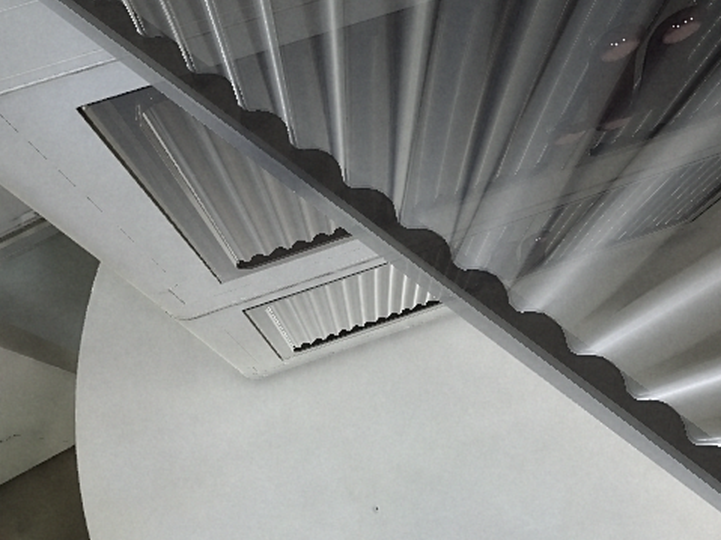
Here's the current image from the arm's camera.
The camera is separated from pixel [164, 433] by 70.3cm.
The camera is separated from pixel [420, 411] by 70.3cm.
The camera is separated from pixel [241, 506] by 68.4cm.
